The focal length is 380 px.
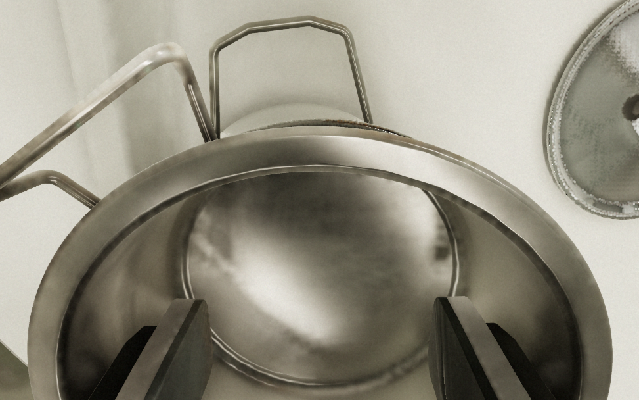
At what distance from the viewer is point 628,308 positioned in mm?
195

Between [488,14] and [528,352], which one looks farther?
[488,14]

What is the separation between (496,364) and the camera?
0.07 m

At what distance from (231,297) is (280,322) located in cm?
1.6

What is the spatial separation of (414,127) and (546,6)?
0.06m

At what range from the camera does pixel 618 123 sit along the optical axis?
15.7 cm

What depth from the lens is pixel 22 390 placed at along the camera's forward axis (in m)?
1.03

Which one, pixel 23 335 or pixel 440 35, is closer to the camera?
pixel 440 35

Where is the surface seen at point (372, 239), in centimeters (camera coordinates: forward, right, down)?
(10.4, 1.4, 1.1)

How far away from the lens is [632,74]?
0.494 ft

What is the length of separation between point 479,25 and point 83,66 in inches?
5.11

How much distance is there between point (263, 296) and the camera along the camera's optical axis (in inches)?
4.38

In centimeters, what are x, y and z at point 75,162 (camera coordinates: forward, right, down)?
(14.4, -9.1, -1.4)

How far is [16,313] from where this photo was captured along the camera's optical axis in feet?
0.53

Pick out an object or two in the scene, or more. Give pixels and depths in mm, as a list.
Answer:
- steel pot (279, 118): 104 mm

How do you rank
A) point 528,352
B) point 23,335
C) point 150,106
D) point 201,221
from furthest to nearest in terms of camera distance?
point 23,335 > point 150,106 > point 201,221 > point 528,352

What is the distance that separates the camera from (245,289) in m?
0.11
